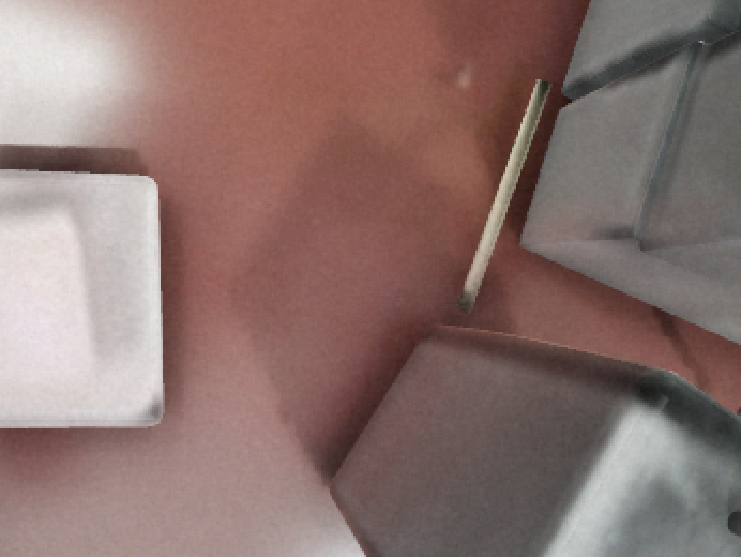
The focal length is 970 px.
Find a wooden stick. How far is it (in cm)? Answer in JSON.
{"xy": [493, 228], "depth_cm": 24.5}
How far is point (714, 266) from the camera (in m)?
0.17
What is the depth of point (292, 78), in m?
0.24
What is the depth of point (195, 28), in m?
0.23
